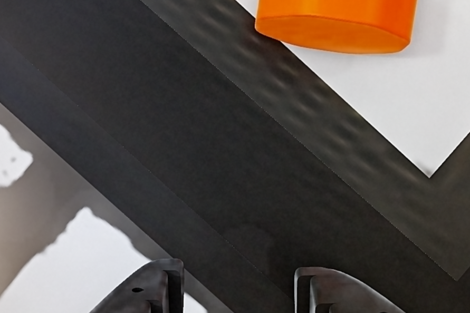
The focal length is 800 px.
Question: Side offset from my fingertips to the spot at column 205, row 95? Use centimeters. Reply in plain English.
Answer: Just about 1.1 cm left.

Question: Identify whether the spot at column 154, row 247 is left or right of the gripper in the image. Reply in plain English.
Answer: Left, judging by the image.

Question: Must the jaws be moved left so they line up with the spot at column 318, row 253? Yes or no?
Answer: No.

Question: If the gripper moves 1.5 cm in the direction it points, is it still short of the spot at column 154, row 247, or not? Yes or no?
Answer: Yes.

